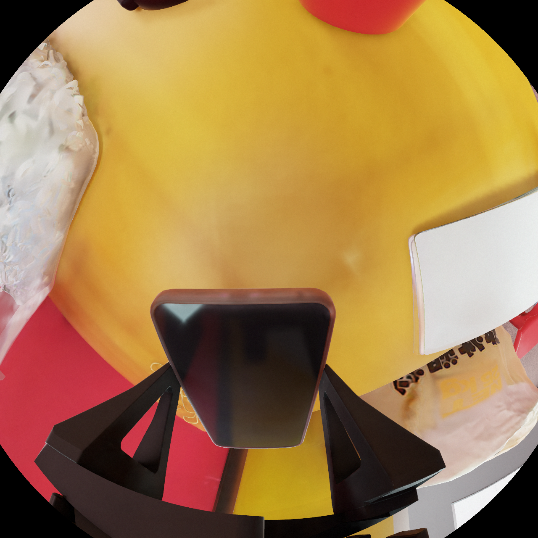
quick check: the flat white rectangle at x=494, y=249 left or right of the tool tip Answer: The answer is right.
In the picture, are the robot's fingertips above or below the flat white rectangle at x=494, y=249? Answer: The robot's fingertips appear below the flat white rectangle at x=494, y=249 in the picture.
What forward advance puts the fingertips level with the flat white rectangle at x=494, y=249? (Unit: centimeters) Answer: Close to 1.9 cm.
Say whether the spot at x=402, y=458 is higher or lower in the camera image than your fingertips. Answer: In the camera image, the spot at x=402, y=458 appears lower than the fingertips.
